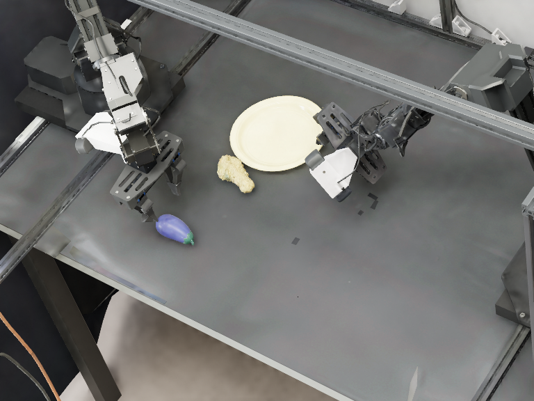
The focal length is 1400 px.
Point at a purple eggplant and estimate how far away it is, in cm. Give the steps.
Position in the image: (171, 223)
Endpoints: (171, 239), (181, 220)
Size in the image = √((181 - 171)² + (239 - 220)²) = 21 px
Actual size ≈ 3.6 cm
Distance from the camera = focal length · actual size / size in the image = 1400 · 3.6 / 21 = 240.0 cm
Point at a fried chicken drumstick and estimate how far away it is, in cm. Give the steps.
Position in the image: (233, 166)
Endpoints: (218, 162), (254, 183)
Size in the image = √((254 - 218)² + (183 - 162)²) = 42 px
Actual size ≈ 7.6 cm
Distance from the camera = focal length · actual size / size in the image = 1400 · 7.6 / 42 = 253.3 cm
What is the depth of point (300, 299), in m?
2.285
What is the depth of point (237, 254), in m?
2.367
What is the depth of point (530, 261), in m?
1.558
